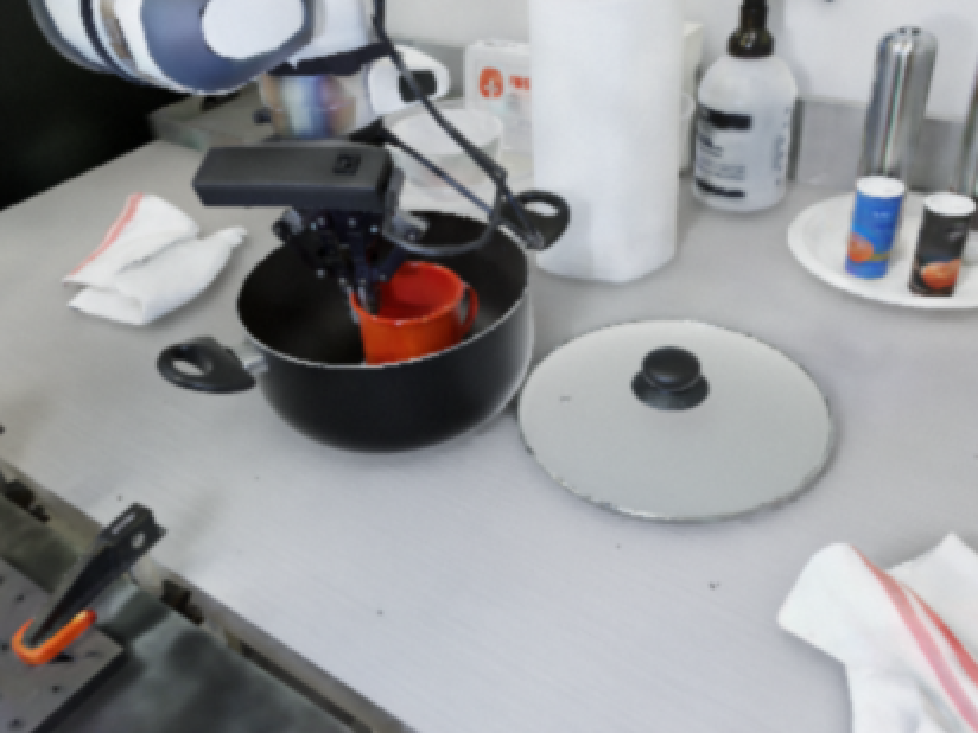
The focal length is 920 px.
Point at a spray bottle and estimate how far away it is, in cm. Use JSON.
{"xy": [748, 141], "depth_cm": 96.8}
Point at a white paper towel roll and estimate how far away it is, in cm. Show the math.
Position in the image: (634, 58)
Opposite edges: (532, 119), (680, 119)
Size in pixels = 680 - 532 = 148 px
Actual size ≈ 13.9 cm
Distance = focal length * actual size / size in pixels = 920 * 13.9 / 148 = 86.4 cm
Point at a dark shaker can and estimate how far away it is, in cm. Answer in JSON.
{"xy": [936, 231], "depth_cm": 81.1}
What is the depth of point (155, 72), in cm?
53.2
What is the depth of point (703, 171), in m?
1.02
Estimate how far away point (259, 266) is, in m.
0.80
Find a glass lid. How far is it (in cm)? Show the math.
Position in the image: (668, 383)
Opposite edges: (515, 421), (832, 421)
Size in pixels = 832 - 515 = 317 px
Actual size ≈ 24.4 cm
Distance = focal length * actual size / size in pixels = 920 * 24.4 / 317 = 70.8 cm
